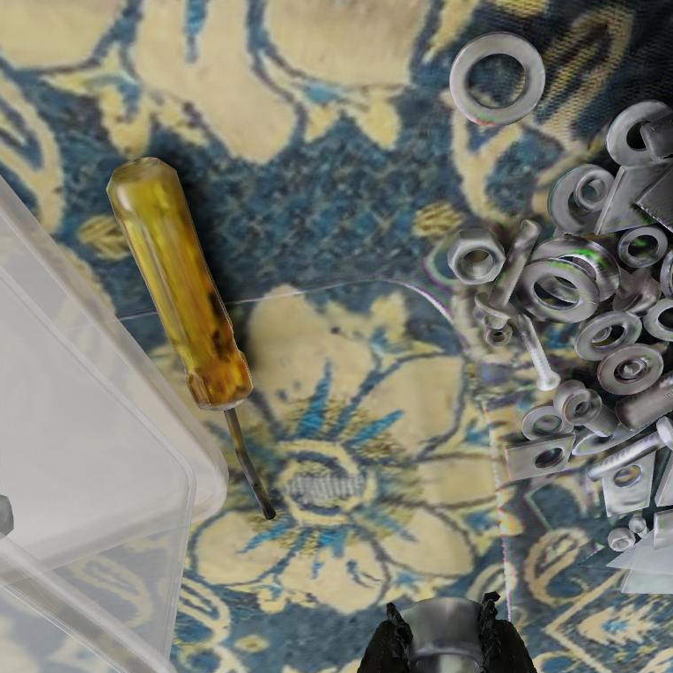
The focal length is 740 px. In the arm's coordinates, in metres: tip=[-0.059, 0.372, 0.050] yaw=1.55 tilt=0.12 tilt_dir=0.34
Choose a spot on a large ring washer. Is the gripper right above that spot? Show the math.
Large ring washer: at (497, 40)
Going straight down, the gripper lands at: (425, 248)
Error right in the image ≈ 0.018 m
Error up in the image ≈ 0.060 m
Image right, in the arm's axes = (cos(yaw), sin(yaw)) = (cos(1.55), sin(1.55)) = (0.021, 1.000)
Image up, in the arm's axes = (-sin(yaw), cos(yaw)) = (-1.000, 0.021)
Move = error right × image right + error up × image up = 0.018 × (0.021, 1.000) + 0.060 × (-1.000, 0.021) = (-0.060, 0.019) m
Goal = tip + move = (-0.059, 0.372) + (-0.060, 0.019) = (-0.119, 0.391) m
Length of the move = √((-0.060)² + 0.019²) = 0.063 m
Lined up (within 0.02 m)? 0.063 ≥ 0.02, so no
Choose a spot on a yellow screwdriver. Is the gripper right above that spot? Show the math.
Yellow screwdriver: at (167, 269)
Going straight down, the gripper lands at: (425, 248)
Error right in the image ≈ -0.069 m
Error up in the image ≈ 0.007 m, ignoring height (the point only appears below the landing spot because of the viewpoint)
Image right, in the arm's axes = (cos(yaw), sin(yaw)) = (cos(1.55), sin(1.55)) = (0.021, 1.000)
Image up, in the arm's axes = (-sin(yaw), cos(yaw)) = (-1.000, 0.021)
Move = error right × image right + error up × image up = -0.069 × (0.021, 1.000) + 0.007 × (-1.000, 0.021) = (-0.008, -0.069) m
Goal = tip + move = (-0.059, 0.372) + (-0.008, -0.069) = (-0.067, 0.303) m
Length of the move = √((-0.008)² + (-0.069)²) = 0.069 m
Lined up (within 0.02 m)? 0.069 ≥ 0.02, so no
